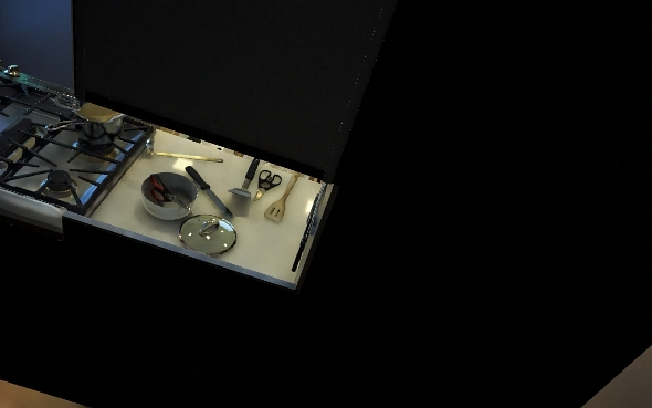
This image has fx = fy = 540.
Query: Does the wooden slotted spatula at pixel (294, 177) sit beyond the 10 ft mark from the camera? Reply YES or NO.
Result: NO
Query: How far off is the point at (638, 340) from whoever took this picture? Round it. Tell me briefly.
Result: 5 ft, roughly.
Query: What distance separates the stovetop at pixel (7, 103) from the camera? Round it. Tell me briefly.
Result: 6 ft or so.
